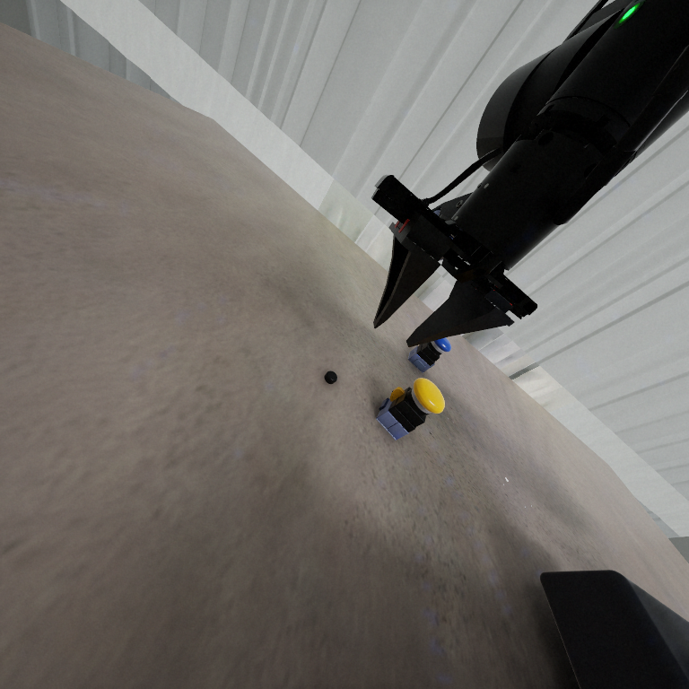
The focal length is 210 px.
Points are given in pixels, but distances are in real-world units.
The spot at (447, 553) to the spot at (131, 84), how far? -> Approximately 95.4 centimetres
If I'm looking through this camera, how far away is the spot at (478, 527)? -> Approximately 23.9 centimetres
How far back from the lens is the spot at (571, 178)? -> Approximately 11.3 centimetres
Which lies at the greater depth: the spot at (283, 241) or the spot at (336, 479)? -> The spot at (283, 241)
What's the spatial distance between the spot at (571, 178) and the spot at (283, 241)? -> Approximately 39.4 centimetres
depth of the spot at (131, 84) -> Approximately 45.3 centimetres
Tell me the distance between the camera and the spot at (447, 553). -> Approximately 19.5 centimetres
